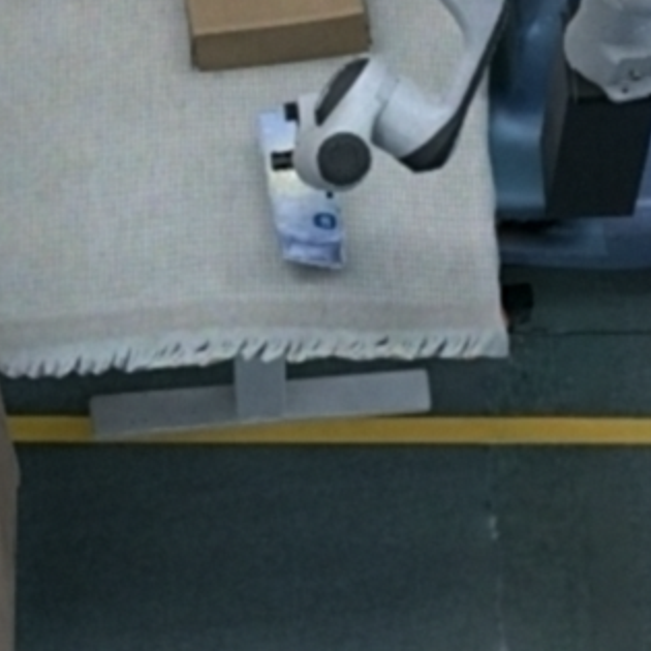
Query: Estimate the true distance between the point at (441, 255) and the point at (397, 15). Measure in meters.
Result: 0.39 meters
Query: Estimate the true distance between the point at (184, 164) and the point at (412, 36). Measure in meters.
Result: 0.39 meters
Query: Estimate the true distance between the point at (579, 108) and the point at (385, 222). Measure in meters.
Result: 0.36 meters
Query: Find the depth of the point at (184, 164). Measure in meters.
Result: 4.29 meters
